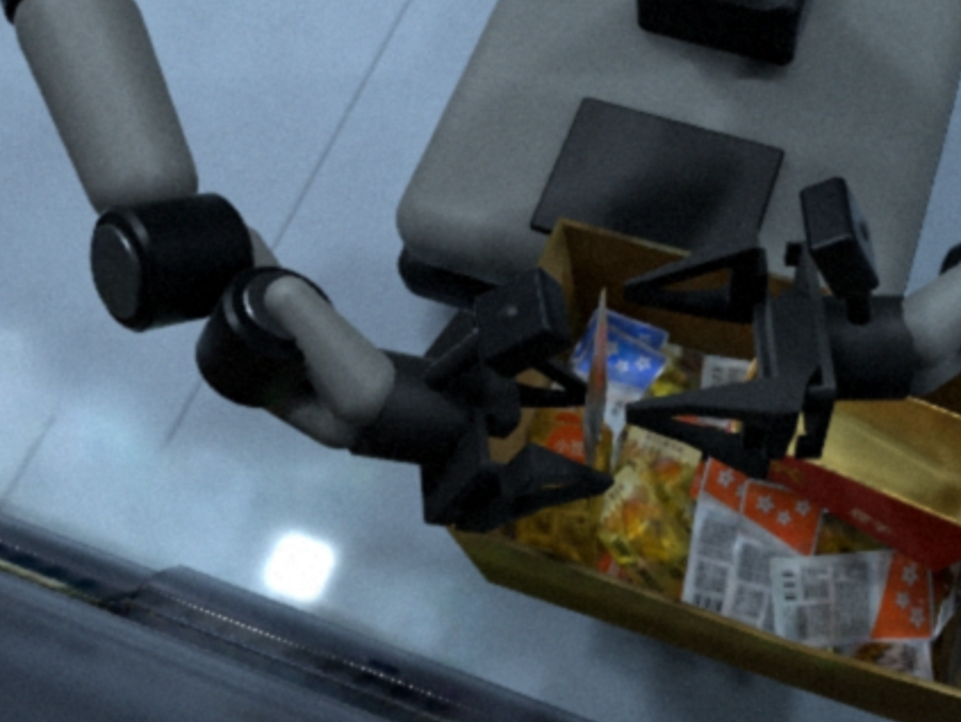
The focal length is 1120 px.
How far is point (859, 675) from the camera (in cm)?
70.9
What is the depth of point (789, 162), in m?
1.041
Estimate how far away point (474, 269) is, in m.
1.047
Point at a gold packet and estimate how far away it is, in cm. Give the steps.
Pixel: (647, 538)
Endpoints: (617, 562), (671, 516)
Size in the image = √((671 − 617)² + (562 − 516)²) = 71 px
Real size ≈ 5.5 cm
Depth = focal length × real size ÷ size in the image = 1120 × 5.5 ÷ 71 = 86.8 cm
